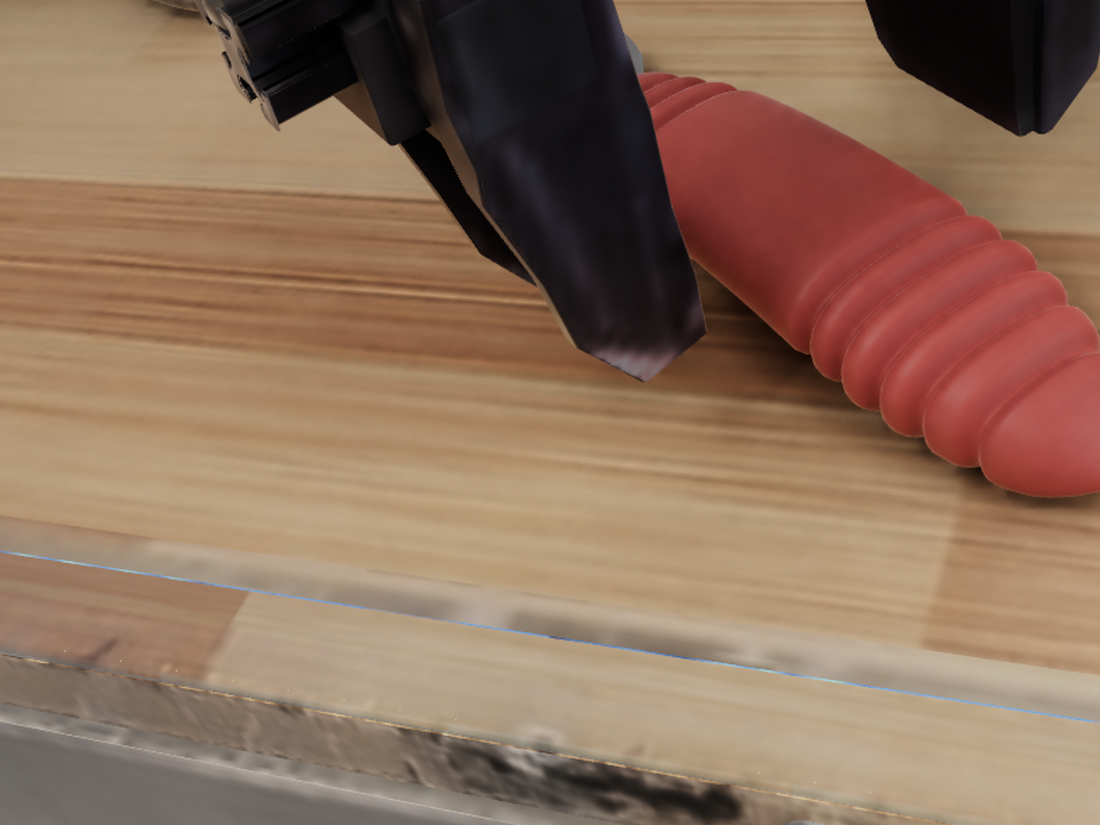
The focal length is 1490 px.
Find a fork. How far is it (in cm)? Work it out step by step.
Pixel: (852, 264)
Edges: (805, 353), (924, 180)
Span in pixels = √((924 − 805)² + (353 − 180)²) = 210 px
Actual span ≈ 2.2 cm
Depth = focal length × actual span ÷ span in pixels = 1490 × 2.2 ÷ 210 = 15.6 cm
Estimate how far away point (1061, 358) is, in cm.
14.0
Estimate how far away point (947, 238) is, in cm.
14.8
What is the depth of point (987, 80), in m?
0.153
